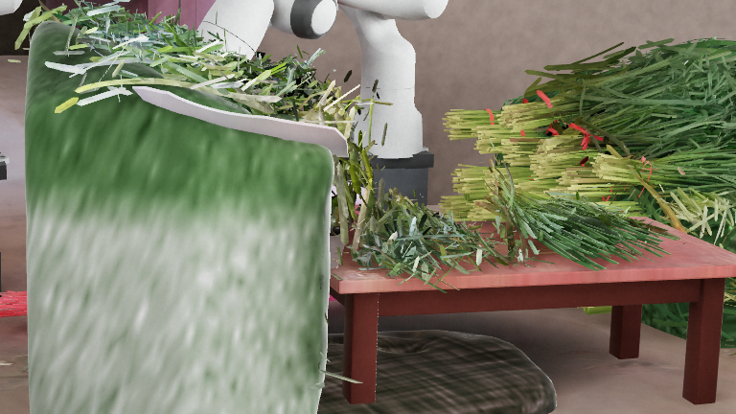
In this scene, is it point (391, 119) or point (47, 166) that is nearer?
point (47, 166)

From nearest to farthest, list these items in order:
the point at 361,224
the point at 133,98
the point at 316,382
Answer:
the point at 133,98, the point at 316,382, the point at 361,224

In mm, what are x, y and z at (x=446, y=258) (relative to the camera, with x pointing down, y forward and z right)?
(73, 2088, 111)

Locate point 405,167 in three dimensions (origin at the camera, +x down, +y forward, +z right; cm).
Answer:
(-8.2, 302.0, 7.8)

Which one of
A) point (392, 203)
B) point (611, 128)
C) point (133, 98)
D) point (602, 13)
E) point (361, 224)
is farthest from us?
point (602, 13)

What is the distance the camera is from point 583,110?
296.6 centimetres

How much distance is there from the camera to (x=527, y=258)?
2.187m

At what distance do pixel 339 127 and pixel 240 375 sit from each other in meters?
0.370

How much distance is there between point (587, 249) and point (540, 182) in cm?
71.9

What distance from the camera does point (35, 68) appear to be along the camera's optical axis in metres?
2.009

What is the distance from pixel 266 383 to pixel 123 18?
600 mm

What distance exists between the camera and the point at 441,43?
12.360 ft

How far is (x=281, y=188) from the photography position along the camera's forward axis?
192.2 centimetres

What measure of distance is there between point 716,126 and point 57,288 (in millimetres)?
1388

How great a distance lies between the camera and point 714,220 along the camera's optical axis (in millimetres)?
2675

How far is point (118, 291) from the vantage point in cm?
193.6

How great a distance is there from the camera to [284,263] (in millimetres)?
1944

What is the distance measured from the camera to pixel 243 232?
6.290ft

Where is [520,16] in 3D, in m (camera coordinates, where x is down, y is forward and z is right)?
(-0.496, 3.836, 0.399)

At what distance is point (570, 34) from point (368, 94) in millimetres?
1072

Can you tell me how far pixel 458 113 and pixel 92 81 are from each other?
132.0 centimetres

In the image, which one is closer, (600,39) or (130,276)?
(130,276)

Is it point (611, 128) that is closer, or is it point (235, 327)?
point (235, 327)
